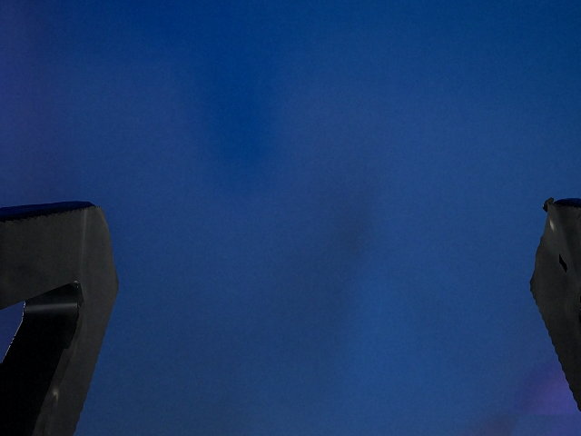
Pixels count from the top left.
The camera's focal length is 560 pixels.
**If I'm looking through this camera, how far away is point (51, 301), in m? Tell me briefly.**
The z-distance from the camera to point (51, 301) is 0.067 meters.

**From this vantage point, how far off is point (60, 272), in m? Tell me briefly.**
The image puts point (60, 272) at a depth of 0.060 meters.

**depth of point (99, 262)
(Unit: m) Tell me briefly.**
The range from the camera to point (99, 262) is 0.073 meters.

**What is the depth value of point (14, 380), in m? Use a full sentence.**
From the viewpoint of this photo, point (14, 380) is 0.062 meters away.

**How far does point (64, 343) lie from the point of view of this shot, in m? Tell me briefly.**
The distance from the camera to point (64, 343) is 0.065 meters.

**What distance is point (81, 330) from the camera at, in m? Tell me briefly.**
Along the camera's viewing axis, point (81, 330) is 0.066 meters out.

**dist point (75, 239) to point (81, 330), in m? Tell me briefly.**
Between point (75, 239) and point (81, 330), the distance is 0.011 meters.

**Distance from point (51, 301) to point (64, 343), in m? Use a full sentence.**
The vector from point (64, 343) to point (51, 301) has a length of 0.006 meters.

